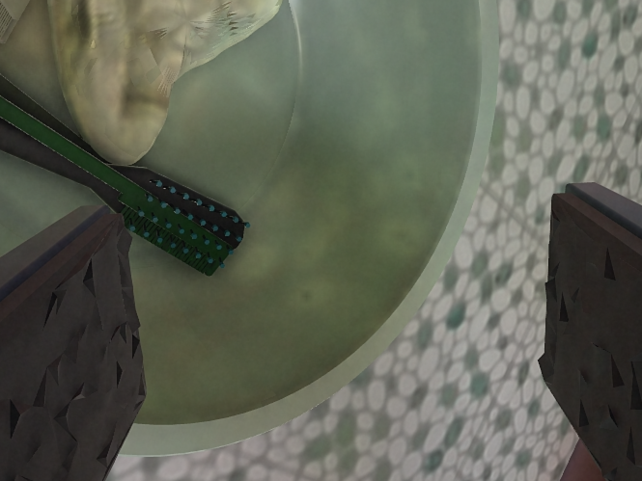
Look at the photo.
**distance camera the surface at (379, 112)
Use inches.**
Roughly 19.4 inches.

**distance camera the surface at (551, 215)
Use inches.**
Roughly 3.5 inches.

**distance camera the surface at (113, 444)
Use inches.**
Roughly 3.1 inches.

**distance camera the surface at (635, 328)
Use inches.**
Roughly 2.5 inches.

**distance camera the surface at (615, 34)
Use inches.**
Roughly 29.4 inches.

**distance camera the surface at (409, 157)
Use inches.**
Roughly 18.6 inches.

